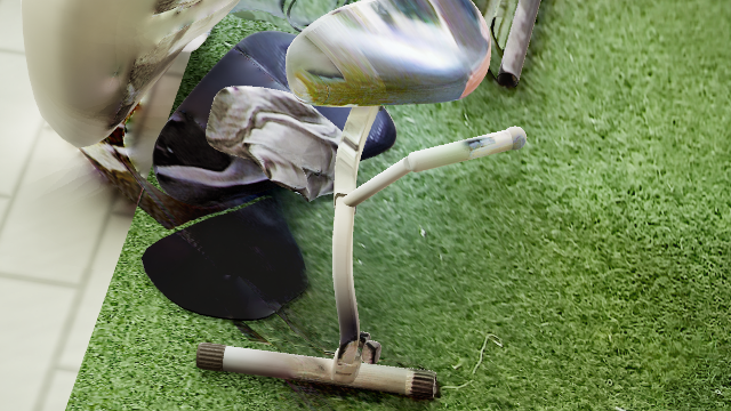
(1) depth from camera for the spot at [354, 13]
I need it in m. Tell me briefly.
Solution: 4.68m or so.
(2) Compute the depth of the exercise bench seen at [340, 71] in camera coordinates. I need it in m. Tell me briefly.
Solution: Approximately 4.57m.
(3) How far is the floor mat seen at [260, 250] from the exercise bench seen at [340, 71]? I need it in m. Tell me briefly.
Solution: Around 0.45m, point to point.
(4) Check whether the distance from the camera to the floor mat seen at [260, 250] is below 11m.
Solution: Yes
